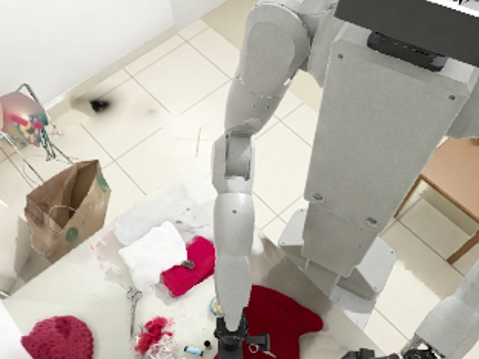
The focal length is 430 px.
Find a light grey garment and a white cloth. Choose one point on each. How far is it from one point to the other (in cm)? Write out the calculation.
Light grey garment: pixel (143, 223), depth ≈ 144.8 cm
White cloth: pixel (149, 261), depth ≈ 138.6 cm
Offset across the image ≈ 12.9 cm
Depth offset = 144.8 - 138.6 = 6.2 cm
Distance = √(offset across the image² + depth offset²) = √(12.9² + 6.2²) = 14.3 cm
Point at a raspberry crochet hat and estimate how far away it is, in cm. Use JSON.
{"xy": [62, 341], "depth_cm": 132.2}
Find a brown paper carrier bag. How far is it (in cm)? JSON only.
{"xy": [83, 184], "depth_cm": 162.9}
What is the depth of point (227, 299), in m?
1.009
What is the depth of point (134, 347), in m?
1.328
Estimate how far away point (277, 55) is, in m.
0.743
